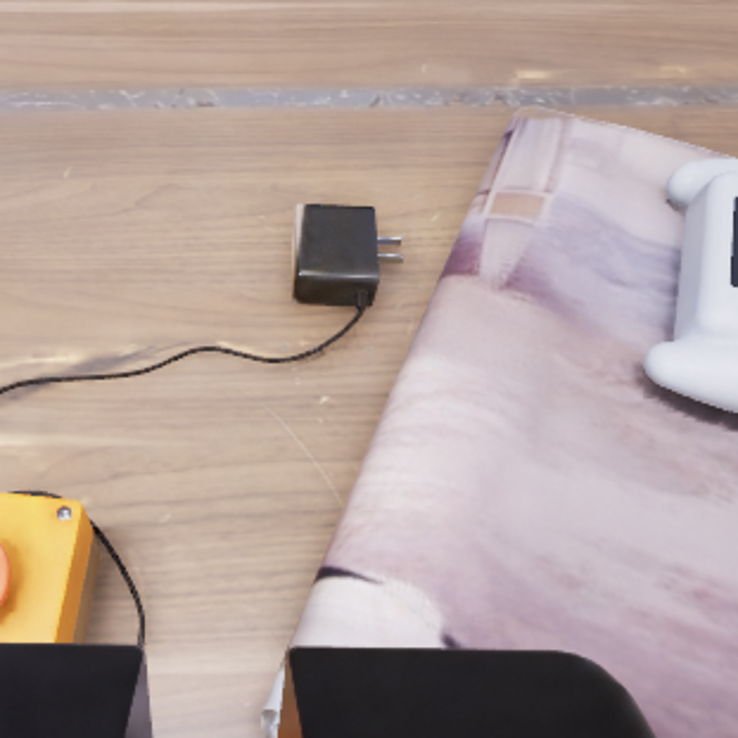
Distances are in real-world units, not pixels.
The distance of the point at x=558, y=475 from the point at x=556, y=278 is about 11.0 cm.
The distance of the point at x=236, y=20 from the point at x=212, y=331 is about 26.5 cm.
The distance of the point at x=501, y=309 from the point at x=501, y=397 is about 5.0 cm.
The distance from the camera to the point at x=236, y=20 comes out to 54.3 cm.
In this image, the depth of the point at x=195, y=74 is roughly 50.8 cm.
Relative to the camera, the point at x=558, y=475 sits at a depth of 36.5 cm.
